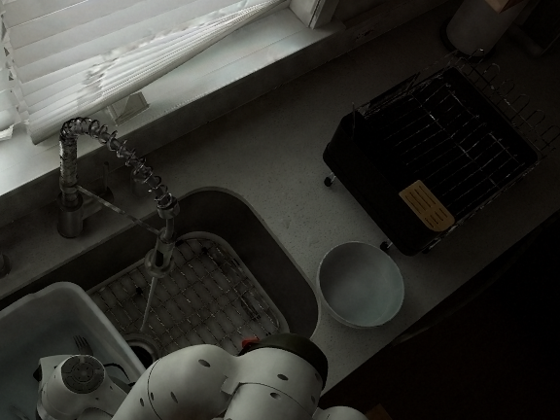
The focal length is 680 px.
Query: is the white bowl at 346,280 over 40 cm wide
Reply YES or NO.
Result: NO
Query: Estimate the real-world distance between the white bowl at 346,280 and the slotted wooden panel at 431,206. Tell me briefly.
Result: Estimated: 24 cm.
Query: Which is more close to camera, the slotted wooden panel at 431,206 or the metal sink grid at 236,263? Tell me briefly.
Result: The slotted wooden panel is in front.
